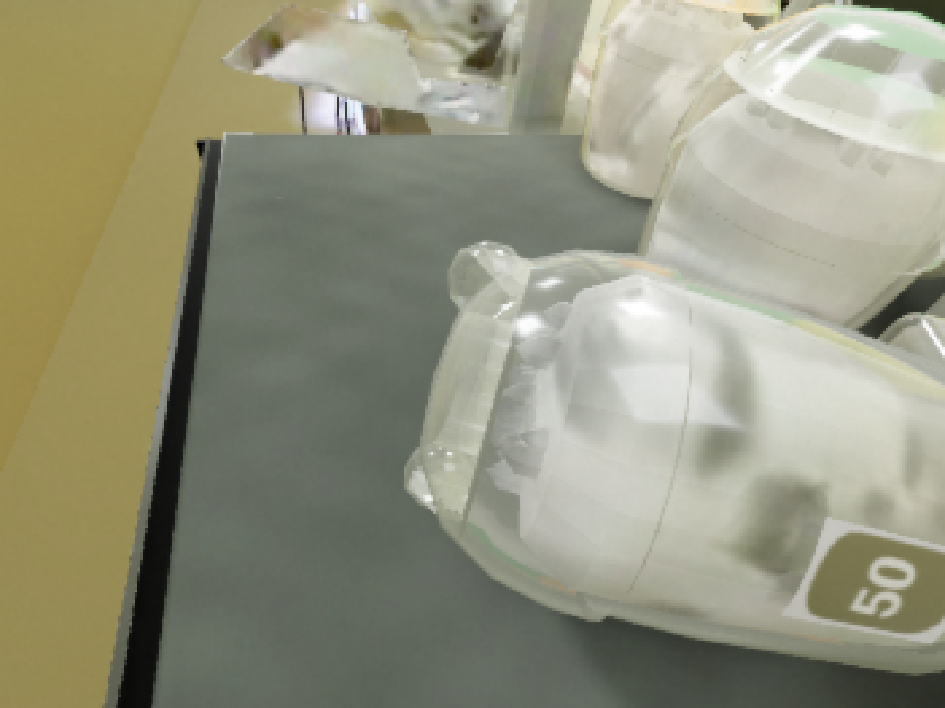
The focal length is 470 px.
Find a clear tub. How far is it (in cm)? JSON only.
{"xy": [755, 456], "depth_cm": 6.9}
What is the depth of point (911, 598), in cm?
6.9
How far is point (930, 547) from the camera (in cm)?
6.8
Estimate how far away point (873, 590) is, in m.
0.07
